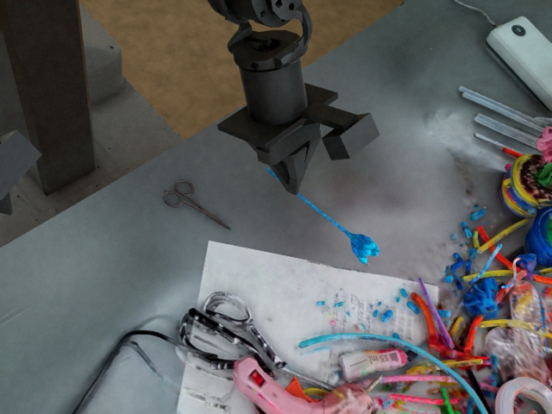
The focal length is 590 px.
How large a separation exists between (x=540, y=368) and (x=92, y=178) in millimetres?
920

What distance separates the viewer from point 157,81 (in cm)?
172.1

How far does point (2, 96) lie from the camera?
1030mm

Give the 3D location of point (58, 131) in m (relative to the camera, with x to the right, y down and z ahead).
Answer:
(-0.390, -0.135, 1.061)

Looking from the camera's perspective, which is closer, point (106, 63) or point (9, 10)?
point (9, 10)

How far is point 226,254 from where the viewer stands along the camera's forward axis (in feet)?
2.075

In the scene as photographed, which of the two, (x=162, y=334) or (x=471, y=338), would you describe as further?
(x=471, y=338)

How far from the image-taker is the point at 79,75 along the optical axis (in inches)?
39.17

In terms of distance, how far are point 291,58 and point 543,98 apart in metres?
0.464

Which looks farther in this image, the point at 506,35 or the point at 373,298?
the point at 506,35

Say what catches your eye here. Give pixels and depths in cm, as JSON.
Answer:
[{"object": "blue pipe cleaner flower", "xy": [363, 247], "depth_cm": 58.7}, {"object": "small tube", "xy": [358, 364], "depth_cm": 58.4}, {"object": "pink hot glue gun", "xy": [243, 367], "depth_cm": 53.7}, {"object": "large scissors", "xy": [282, 366], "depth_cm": 57.0}, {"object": "white power bank", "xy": [532, 72], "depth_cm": 80.5}]

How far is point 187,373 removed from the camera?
56.0 cm

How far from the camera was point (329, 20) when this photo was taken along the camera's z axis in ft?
6.595

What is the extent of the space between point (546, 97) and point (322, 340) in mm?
474

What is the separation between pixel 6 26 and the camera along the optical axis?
2.715 feet

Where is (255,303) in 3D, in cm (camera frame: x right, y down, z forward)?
(-2.1, 9.9, 60.9)

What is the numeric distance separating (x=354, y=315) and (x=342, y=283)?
0.123 feet

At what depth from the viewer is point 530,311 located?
645 mm
